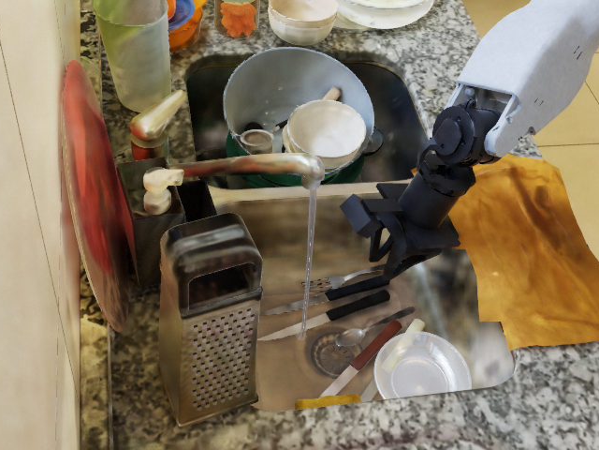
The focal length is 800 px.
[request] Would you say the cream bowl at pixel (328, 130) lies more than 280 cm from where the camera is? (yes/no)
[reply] No.
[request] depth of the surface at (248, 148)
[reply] 114.0 cm.
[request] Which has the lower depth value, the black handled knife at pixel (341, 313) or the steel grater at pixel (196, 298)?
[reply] The steel grater.
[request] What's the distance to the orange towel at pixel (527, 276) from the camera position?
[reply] 95.3 cm.
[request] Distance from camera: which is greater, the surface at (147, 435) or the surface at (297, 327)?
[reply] The surface at (297, 327).
